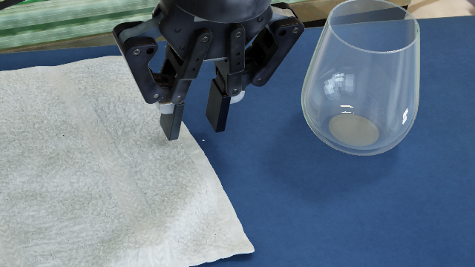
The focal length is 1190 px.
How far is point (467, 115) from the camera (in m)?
0.973
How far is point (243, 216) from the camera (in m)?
0.837
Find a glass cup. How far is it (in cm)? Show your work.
Position in the image: (346, 84)
Edge pixels: (305, 77), (419, 77)
Size in pixels = 419 - 305 = 114 px
True size ≈ 8.5 cm
Depth = focal length · true size / size in pixels = 1190 · 8.5 / 114 = 88.7 cm
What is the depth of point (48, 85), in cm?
90.8
